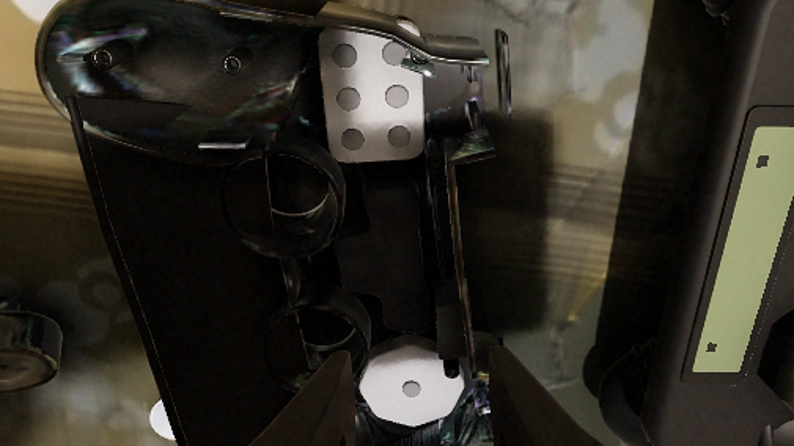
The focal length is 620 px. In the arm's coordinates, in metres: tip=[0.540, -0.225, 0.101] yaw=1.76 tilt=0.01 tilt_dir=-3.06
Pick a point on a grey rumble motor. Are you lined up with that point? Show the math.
Grey rumble motor: at (25, 363)
Going straight down, the gripper lands at: (417, 240)
Offset right in the image ≈ -0.111 m
Offset up in the image ≈ -0.031 m
Image right, in the arm's axes = (cos(yaw), sin(yaw)) = (cos(1.76), sin(1.76)) = (-0.188, 0.982)
Image up, in the arm's axes = (-sin(yaw), cos(yaw)) = (-0.982, -0.188)
Move = offset right × image right + offset up × image up = -0.111 × (-0.188, 0.982) + (-0.031) × (-0.982, -0.188) = (0.051, -0.103) m
Target = tip + move = (0.540, -0.225) + (0.051, -0.103) = (0.591, -0.328) m
Distance to move = √(0.051² + (-0.103)²) = 0.115 m
Lined up (within 0.02 m)? 0.115 ≥ 0.02, so no
